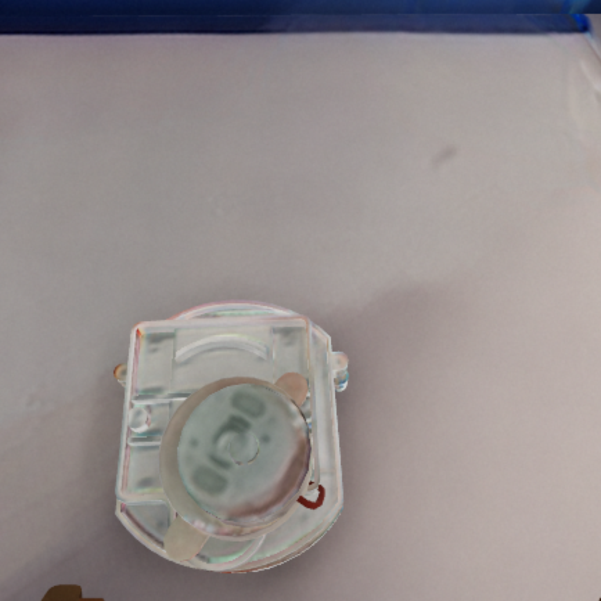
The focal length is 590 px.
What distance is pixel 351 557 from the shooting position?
0.17 metres

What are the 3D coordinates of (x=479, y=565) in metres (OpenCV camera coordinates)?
(0.051, 0.074, 0.172)

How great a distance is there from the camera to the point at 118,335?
0.20 metres

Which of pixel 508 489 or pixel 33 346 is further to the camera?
pixel 33 346

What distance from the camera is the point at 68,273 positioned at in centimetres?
21.3

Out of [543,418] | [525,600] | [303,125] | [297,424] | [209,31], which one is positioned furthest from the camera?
[209,31]

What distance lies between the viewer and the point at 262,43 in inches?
10.40

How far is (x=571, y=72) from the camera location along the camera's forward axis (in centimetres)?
25.5

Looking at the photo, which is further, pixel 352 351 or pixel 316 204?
pixel 316 204

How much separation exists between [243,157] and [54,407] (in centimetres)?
11.6

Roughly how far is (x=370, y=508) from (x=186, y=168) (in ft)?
0.47

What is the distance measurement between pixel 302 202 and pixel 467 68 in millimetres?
104

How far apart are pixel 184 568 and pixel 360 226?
0.414ft

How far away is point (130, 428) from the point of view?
0.463ft

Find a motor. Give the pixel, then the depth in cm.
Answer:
[244, 431], 11.2 cm

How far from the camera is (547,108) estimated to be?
0.25 metres

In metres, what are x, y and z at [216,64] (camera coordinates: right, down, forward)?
(-0.038, -0.106, 0.259)

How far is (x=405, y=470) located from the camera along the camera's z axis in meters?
0.18
